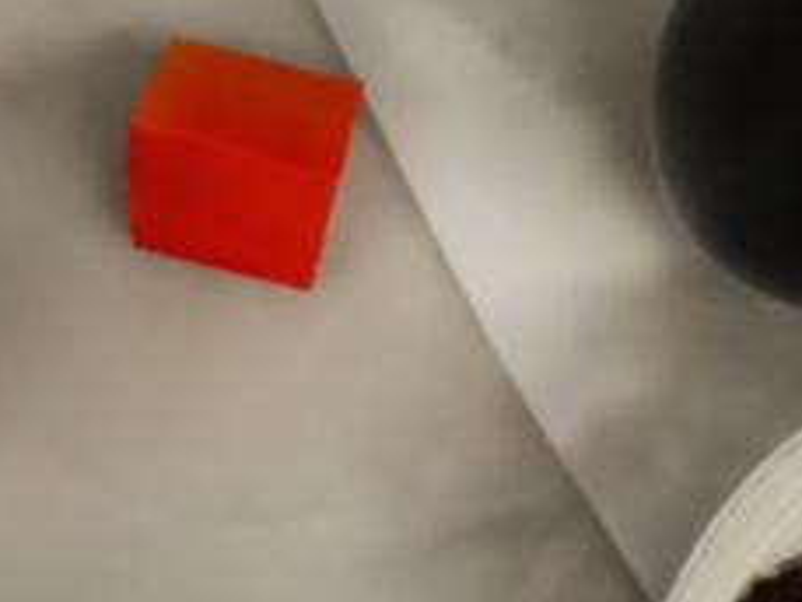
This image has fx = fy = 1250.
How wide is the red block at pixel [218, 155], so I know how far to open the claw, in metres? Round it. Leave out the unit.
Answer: 0.04
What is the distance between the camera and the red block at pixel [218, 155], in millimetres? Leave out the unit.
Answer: 234
